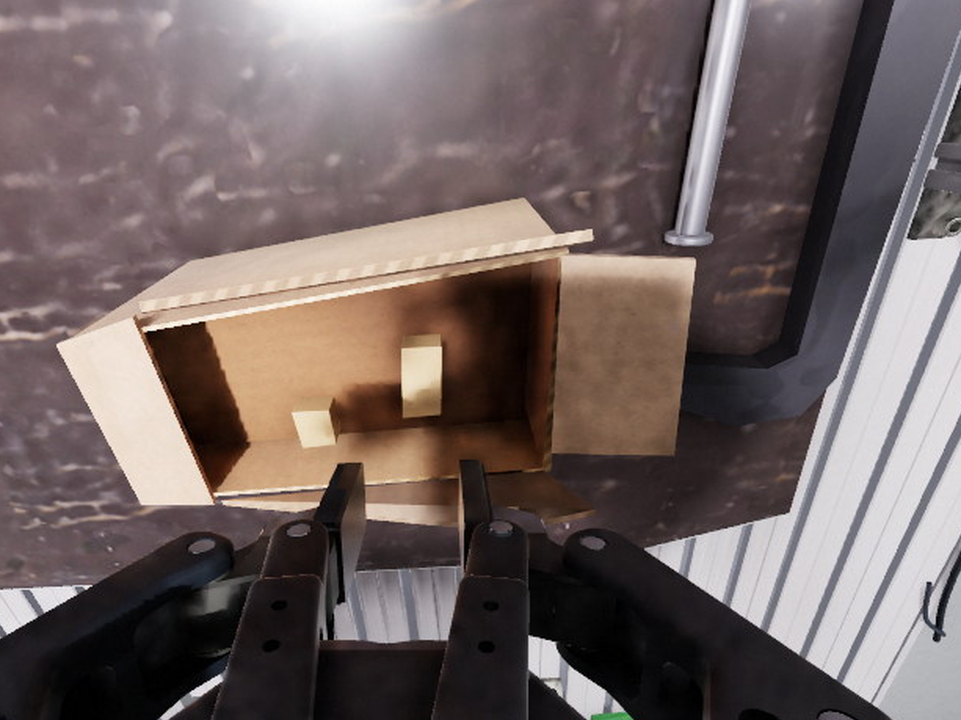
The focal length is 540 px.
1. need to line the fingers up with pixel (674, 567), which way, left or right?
right
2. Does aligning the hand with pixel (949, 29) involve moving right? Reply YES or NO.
YES.
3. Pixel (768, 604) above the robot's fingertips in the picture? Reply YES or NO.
NO.
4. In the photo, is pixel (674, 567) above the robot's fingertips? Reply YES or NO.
NO.
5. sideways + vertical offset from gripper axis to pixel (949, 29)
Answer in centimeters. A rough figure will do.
23 right; 16 up
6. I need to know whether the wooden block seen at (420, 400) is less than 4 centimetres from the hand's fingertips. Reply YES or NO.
NO.
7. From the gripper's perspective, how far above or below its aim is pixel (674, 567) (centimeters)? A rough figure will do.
18 down
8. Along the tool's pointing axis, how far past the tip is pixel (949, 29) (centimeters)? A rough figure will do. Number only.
13
